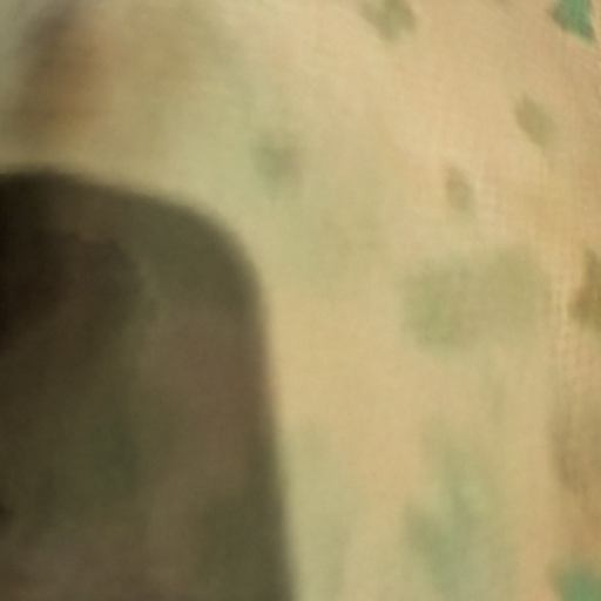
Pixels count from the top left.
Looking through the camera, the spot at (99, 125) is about 6.4 cm away.
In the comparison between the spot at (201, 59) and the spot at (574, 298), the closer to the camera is the spot at (201, 59).
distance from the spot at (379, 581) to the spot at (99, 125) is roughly 5.3 cm
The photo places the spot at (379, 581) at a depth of 6.7 cm.
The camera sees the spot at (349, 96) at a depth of 8.5 cm.
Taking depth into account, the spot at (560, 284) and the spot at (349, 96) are 4.3 cm apart.
